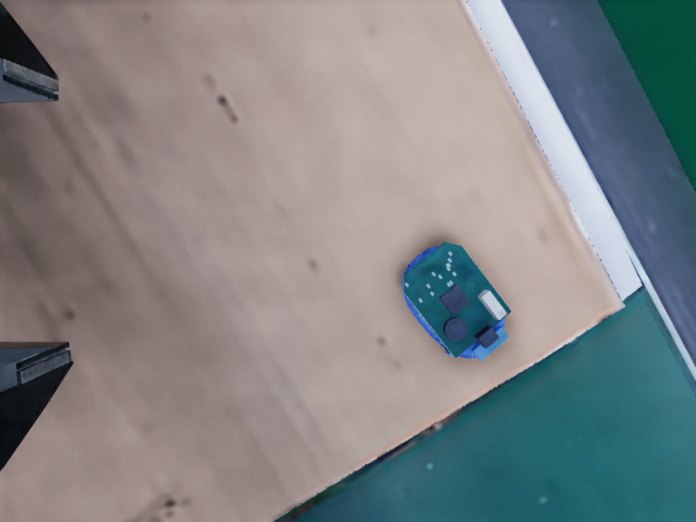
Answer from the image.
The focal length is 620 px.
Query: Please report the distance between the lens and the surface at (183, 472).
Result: ~235 mm
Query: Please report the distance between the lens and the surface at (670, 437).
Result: ~268 mm
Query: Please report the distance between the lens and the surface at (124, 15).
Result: ~225 mm
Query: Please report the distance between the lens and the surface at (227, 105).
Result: ~231 mm
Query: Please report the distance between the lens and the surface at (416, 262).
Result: ~241 mm
